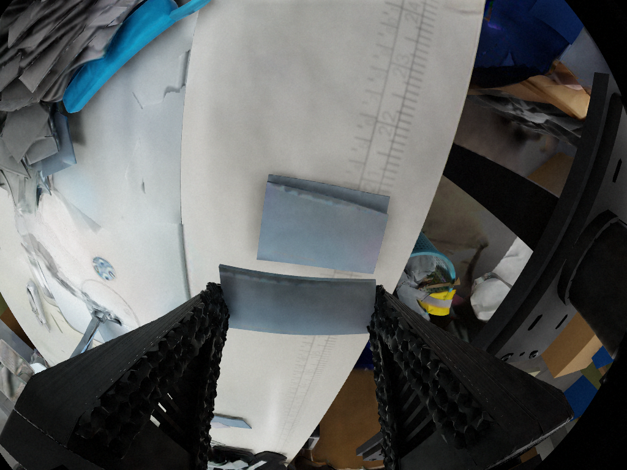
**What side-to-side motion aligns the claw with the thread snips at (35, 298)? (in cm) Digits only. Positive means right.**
-29.8

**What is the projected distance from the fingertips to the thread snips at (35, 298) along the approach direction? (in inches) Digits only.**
1.6

